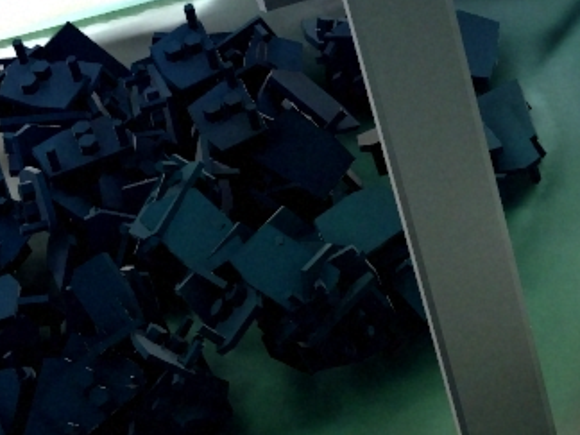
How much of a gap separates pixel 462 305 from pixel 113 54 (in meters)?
0.58

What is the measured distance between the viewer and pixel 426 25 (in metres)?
1.65

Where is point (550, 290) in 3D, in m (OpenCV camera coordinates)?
(0.136, 0.038, 2.078)

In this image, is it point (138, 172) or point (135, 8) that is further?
point (135, 8)

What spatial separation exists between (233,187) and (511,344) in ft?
1.24

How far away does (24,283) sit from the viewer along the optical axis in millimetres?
2168

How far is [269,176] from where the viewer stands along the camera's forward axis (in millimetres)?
2108

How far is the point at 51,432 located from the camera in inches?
80.85

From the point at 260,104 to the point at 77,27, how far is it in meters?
0.21

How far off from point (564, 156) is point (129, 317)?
10.65 inches

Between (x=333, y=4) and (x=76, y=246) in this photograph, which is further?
(x=333, y=4)

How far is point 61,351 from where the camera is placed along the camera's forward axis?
2.12m

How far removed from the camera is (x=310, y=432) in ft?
6.69

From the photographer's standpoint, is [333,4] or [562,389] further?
[333,4]

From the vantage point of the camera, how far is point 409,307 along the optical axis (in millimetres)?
2051

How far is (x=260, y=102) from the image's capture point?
2.14 metres

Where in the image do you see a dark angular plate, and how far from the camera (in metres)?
(54,81), 2.200 metres

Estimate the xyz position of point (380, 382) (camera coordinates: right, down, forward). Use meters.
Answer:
(0.047, 0.085, 2.056)
